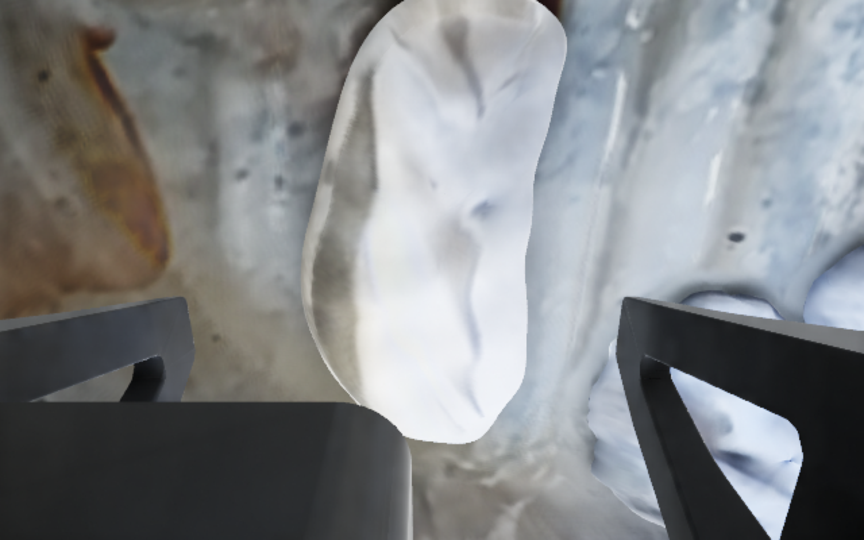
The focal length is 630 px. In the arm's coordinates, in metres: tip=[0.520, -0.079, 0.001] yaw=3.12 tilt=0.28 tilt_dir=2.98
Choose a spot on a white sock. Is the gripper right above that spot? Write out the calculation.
White sock: at (429, 77)
Where the gripper would land: (383, 280)
Gap right in the picture ≈ 0.012 m
Gap up in the picture ≈ 0.046 m
Picture right, in the arm's axes = (cos(yaw), sin(yaw)) = (cos(3.12), sin(3.12)) = (-1.000, 0.022)
Picture up, in the arm's axes = (-sin(yaw), cos(yaw)) = (-0.022, -1.000)
Move = gap right × picture right + gap up × picture up = 0.012 × (-1.000, 0.022) + 0.046 × (-0.022, -1.000) = (-0.013, -0.046) m
New position = tip + move = (0.520, -0.079) + (-0.013, -0.046) = (0.507, -0.125) m
Length of the move = √((-0.013)² + (-0.046)²) = 0.048 m
Lined up (within 0.02 m)? 0.048 ≥ 0.02, so no
